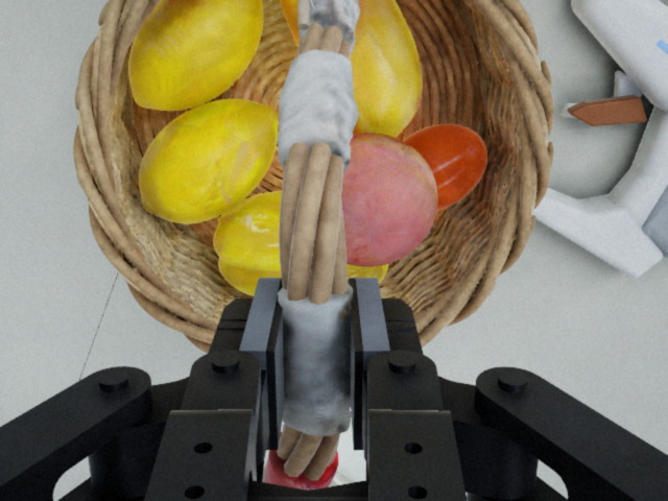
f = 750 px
If you stretched a string from the spot at pixel (538, 379) straight to the spot at pixel (407, 221), how long would it be? 19.6 centimetres
Okay, the spot at pixel (278, 335) versus the spot at pixel (407, 221): which one's closer to the camera? the spot at pixel (278, 335)
quick q: the spot at pixel (337, 139) farther from cam than the spot at pixel (57, 462)? Reply YES or NO. YES
Tell me: the spot at pixel (576, 139) or the spot at pixel (538, 379), which is nearer the camera? the spot at pixel (538, 379)
Based on this photo, what's the distance between the spot at pixel (57, 462) and the spot at pixel (278, 335)? 4.9 centimetres
From the camera, how far is the spot at pixel (244, 404)? 12.1 centimetres
How much is the distance from the spot at pixel (337, 139) to the spot at pixel (244, 404)? 6.1 centimetres
